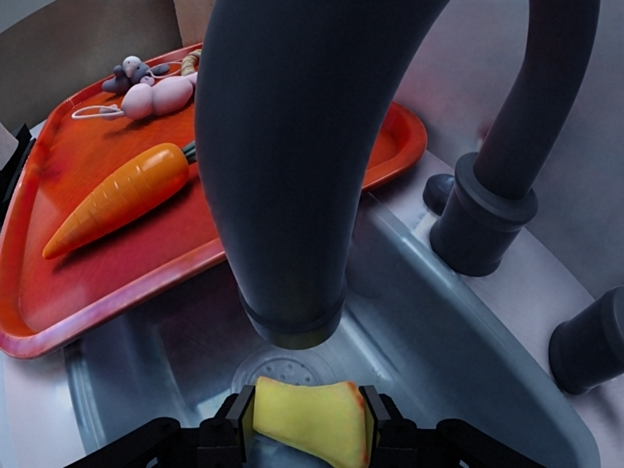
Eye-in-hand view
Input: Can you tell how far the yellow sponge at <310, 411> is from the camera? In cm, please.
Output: Approximately 11.1 centimeters.
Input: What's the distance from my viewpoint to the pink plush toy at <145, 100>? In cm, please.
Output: 20.1 centimeters.
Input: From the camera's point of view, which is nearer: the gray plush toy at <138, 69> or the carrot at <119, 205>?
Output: The carrot is the nearer one.
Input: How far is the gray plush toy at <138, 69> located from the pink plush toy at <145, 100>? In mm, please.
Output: Looks like 129 millimeters.
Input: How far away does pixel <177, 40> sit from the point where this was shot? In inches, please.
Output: Maybe 15.0 inches.
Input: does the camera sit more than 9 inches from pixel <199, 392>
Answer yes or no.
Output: no
